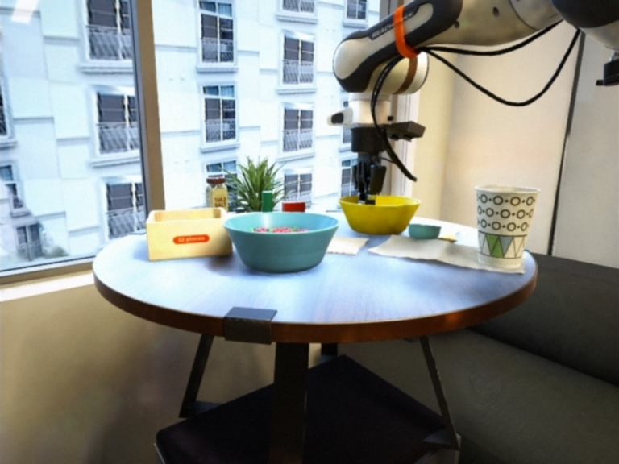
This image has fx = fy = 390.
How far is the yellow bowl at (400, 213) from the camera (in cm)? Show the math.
Actual size ≈ 14.3 cm
Edge pixels: (344, 215), (414, 215)
Apparent size = 414 - 344 = 70 px
Distance from the camera = focal length · actual size / apparent size = 390 · 14.3 / 70 = 79.7 cm
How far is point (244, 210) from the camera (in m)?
1.48
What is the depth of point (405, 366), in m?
1.54
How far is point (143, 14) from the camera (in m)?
1.20
